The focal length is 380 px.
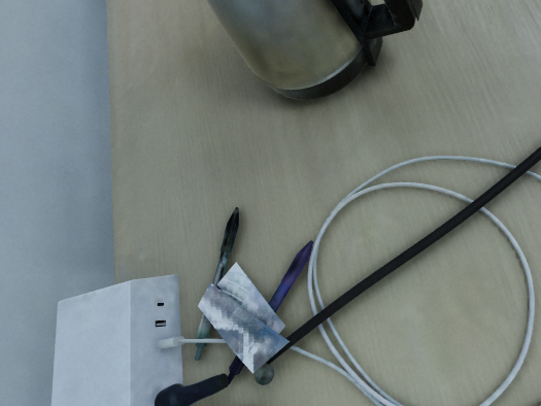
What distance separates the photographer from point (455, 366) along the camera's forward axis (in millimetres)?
262

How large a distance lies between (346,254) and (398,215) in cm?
5.7

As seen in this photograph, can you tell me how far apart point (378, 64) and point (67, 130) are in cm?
44.5

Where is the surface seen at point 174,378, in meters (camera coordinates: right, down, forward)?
(-0.074, 0.155, 0.374)

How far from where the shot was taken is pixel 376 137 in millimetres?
340

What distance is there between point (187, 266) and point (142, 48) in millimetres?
299

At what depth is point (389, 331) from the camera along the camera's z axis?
0.294 meters

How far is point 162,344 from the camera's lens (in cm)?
36.3

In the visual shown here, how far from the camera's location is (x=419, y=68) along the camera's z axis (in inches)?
13.16

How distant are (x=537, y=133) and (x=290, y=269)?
0.244 m

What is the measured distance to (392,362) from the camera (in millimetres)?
288

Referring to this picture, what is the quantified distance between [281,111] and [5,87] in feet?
1.161

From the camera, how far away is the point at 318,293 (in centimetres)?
33.0

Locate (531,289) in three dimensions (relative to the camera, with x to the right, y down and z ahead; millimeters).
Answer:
(196, 66, 241)

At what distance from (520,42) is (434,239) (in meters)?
0.200

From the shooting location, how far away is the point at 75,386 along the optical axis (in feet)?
1.189

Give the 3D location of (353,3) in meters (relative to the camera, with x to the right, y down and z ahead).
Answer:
(0.073, -0.167, 0.300)

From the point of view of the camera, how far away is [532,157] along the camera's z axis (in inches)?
9.99
